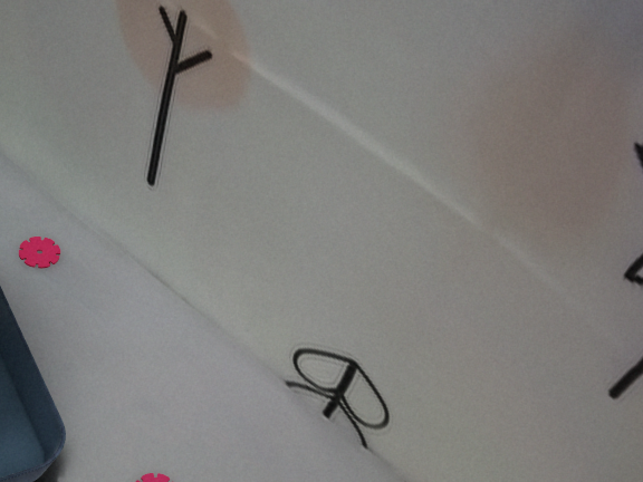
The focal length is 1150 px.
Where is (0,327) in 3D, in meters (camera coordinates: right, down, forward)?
(-0.241, 0.065, 0.861)

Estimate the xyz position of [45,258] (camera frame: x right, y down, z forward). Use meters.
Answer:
(-0.226, 0.014, 0.936)

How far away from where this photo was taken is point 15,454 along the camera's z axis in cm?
80.9

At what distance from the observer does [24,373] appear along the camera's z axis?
83.4 centimetres

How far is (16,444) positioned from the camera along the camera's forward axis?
81.4cm

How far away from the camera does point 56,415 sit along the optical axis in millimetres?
798

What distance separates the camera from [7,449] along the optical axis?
31.91 inches

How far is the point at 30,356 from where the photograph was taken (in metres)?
0.825

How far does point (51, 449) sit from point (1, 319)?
115mm

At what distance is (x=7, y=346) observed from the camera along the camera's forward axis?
853 millimetres

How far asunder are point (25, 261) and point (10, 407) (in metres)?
0.142

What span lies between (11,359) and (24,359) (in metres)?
0.020

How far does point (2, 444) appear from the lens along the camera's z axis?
0.812 metres

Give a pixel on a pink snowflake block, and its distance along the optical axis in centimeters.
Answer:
(47, 244), 94.6 centimeters
